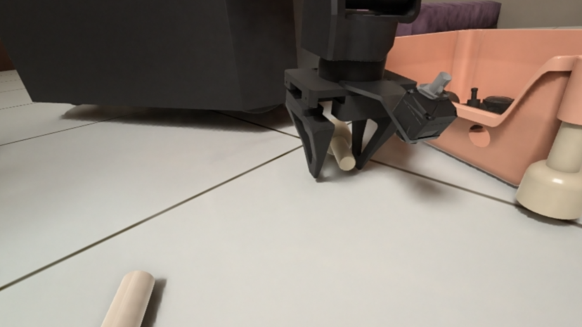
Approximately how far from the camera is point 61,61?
1.565ft

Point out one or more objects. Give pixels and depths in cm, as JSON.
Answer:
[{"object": "cream leg", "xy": [551, 186], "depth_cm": 19.1}, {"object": "cream tube", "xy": [120, 320], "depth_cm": 15.0}]

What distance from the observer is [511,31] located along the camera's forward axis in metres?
0.389

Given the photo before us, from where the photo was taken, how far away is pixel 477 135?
14.19 inches

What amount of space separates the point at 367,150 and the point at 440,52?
0.297 metres

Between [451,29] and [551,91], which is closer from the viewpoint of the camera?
[551,91]

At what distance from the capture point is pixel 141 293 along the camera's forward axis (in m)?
0.168

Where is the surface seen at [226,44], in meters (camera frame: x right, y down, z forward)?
(-0.081, -0.151, 0.349)

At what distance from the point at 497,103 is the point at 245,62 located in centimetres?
34.6

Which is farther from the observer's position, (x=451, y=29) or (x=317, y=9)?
(x=451, y=29)

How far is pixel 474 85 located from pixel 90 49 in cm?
62.4

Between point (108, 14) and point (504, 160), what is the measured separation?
51.9cm

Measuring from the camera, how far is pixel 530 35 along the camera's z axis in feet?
1.205

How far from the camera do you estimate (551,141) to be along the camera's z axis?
0.691 feet

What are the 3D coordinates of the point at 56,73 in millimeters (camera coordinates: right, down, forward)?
(-410, -159, 495)

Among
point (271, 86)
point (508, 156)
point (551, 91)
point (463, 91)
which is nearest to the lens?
point (551, 91)

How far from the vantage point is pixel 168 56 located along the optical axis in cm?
39.0

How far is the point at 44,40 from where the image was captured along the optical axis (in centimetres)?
46.8
